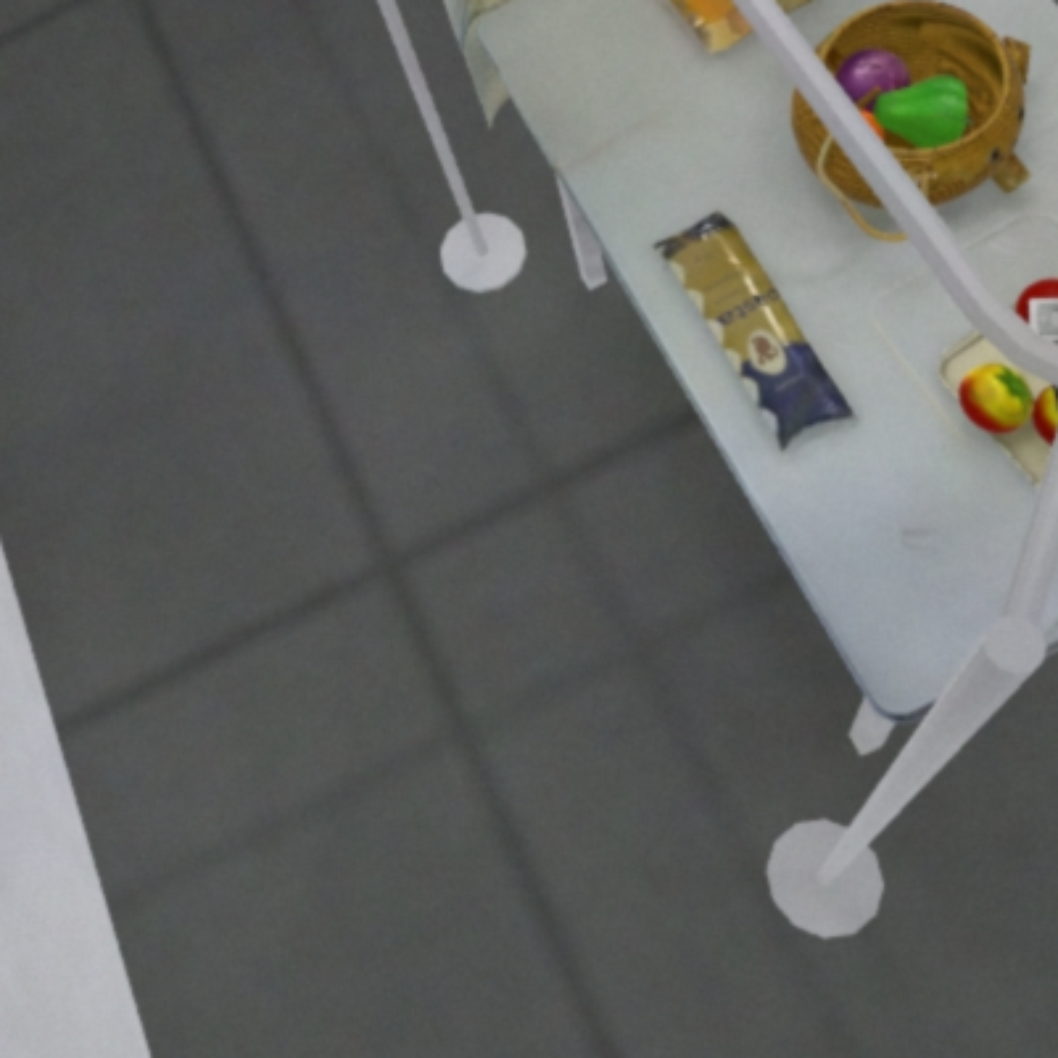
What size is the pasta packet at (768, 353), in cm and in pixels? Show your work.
Actual size ~ 27.8 cm
Opposite edges: (688, 226), (814, 426)
Size in the image = sqrt((814 - 688)**2 + (426 - 226)**2) = 236 px
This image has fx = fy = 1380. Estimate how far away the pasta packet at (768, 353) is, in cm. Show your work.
Distance from the camera = focal length * actual size / size in the image = 1380 * 27.8 / 236 = 162.6 cm
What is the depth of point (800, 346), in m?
1.531
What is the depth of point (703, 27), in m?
1.721
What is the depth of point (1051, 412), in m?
1.392
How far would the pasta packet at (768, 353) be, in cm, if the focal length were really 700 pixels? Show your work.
Distance from the camera = focal length * actual size / size in the image = 700 * 27.8 / 236 = 82.5 cm
